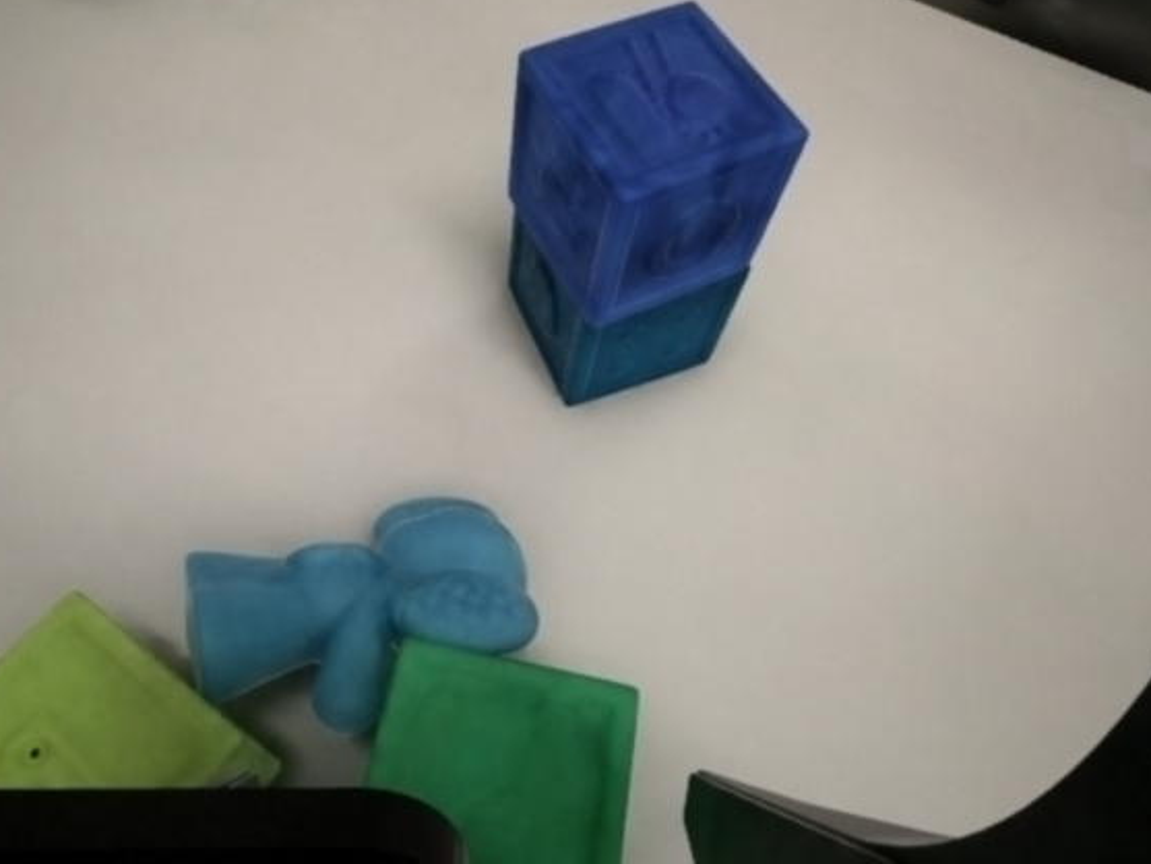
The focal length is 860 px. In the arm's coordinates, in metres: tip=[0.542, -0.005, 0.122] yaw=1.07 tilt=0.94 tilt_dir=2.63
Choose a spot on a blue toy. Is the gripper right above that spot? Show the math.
Blue toy: at (453, 561)
Going straight down, the gripper lands at: (471, 805)
Error right in the picture ≈ -0.005 m
Error up in the picture ≈ 0.057 m
Picture right, in the arm's axes = (cos(yaw), sin(yaw)) = (cos(1.07), sin(1.07)) = (0.480, 0.877)
Picture up, in the arm's axes = (-sin(yaw), cos(yaw)) = (-0.877, 0.480)
Move = error right × picture right + error up × picture up = -0.005 × (0.480, 0.877) + 0.057 × (-0.877, 0.480) = (-0.052, 0.023) m
Goal = tip + move = (0.542, -0.005) + (-0.052, 0.023) = (0.490, 0.018) m
Length of the move = √((-0.052)² + 0.023²) = 0.057 m
Lined up (within 0.02 m)? 0.057 ≥ 0.02, so no
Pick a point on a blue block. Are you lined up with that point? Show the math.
Blue block: at (643, 166)
Going straight down, the gripper lands at: (471, 805)
Error right in the picture ≈ 0.036 m
Error up in the picture ≈ 0.129 m
Picture right, in the arm's axes = (cos(yaw), sin(yaw)) = (cos(1.07), sin(1.07)) = (0.480, 0.877)
Picture up, in the arm's axes = (-sin(yaw), cos(yaw)) = (-0.877, 0.480)
Move = error right × picture right + error up × picture up = 0.036 × (0.480, 0.877) + 0.129 × (-0.877, 0.480) = (-0.096, 0.093) m
Goal = tip + move = (0.542, -0.005) + (-0.096, 0.093) = (0.446, 0.088) m
Length of the move = √((-0.096)² + 0.093²) = 0.134 m
Lined up (within 0.02 m)? 0.134 ≥ 0.02, so no
